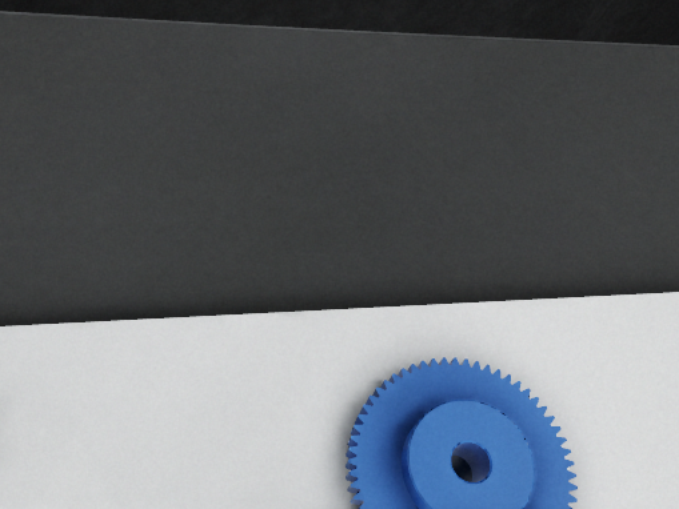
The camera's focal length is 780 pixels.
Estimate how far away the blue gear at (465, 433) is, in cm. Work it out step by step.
True size ~ 5.9 cm
Edges: (350, 433), (558, 433)
Size in pixels = 558 - 350 = 208 px
Distance from the camera = focal length * true size / size in pixels = 780 * 5.9 / 208 = 22.1 cm
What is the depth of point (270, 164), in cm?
28.5
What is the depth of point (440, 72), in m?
0.304
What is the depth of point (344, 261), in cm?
26.6
